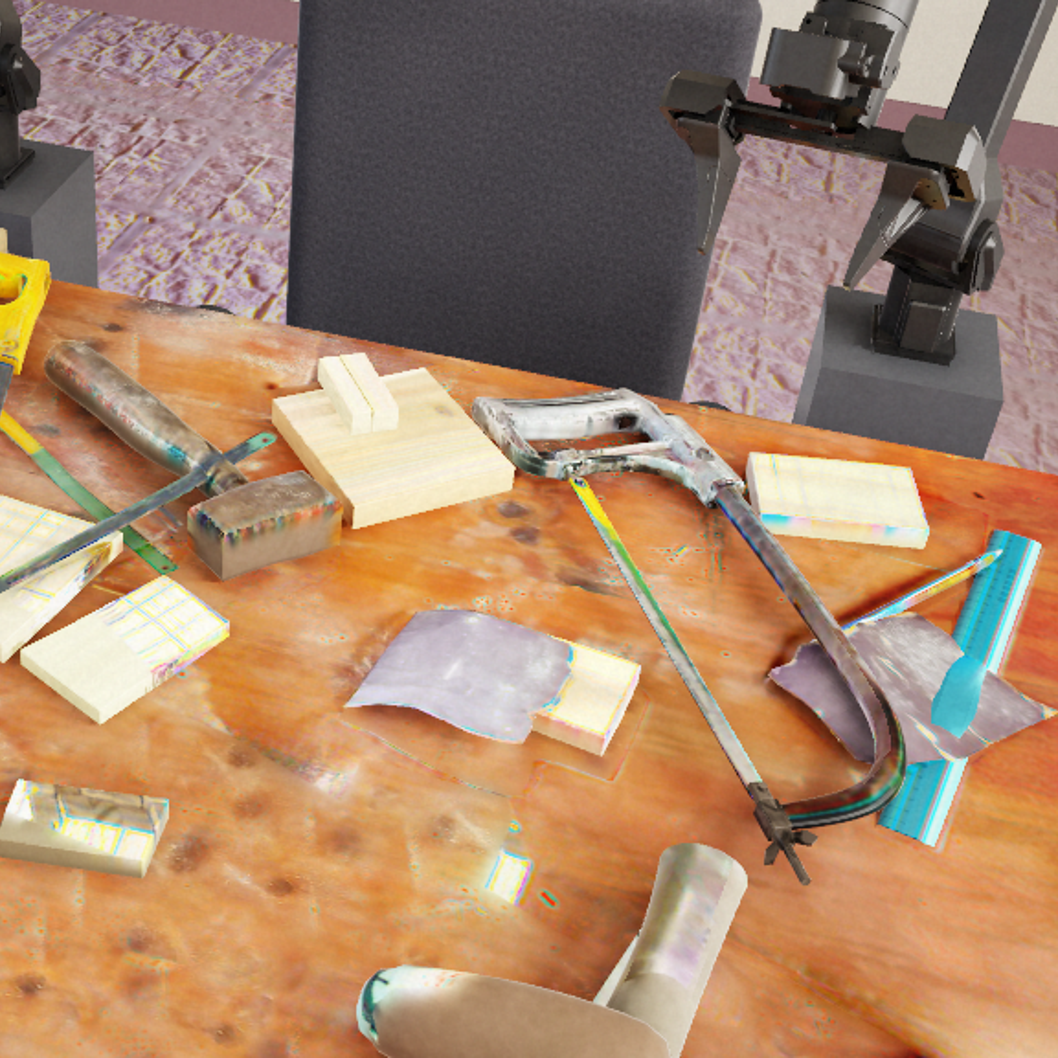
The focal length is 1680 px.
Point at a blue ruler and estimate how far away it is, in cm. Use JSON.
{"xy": [954, 715], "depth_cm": 99.6}
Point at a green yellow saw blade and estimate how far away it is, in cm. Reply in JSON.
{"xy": [100, 515], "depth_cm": 109.1}
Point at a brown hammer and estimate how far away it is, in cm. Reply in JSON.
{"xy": [236, 533], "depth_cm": 102.6}
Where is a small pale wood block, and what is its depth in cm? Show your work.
Pixel: (377, 403)
Endpoints: (334, 407), (379, 380)
Apparent size = sqrt((379 - 334)^2 + (407 - 380)^2) = 52 px
Physical size: about 3.7 cm
Distance = focal length * physical size / apparent size = 1680 * 3.7 / 52 = 119.5 cm
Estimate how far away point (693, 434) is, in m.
1.177
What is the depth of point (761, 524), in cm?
110.0
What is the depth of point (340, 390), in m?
1.165
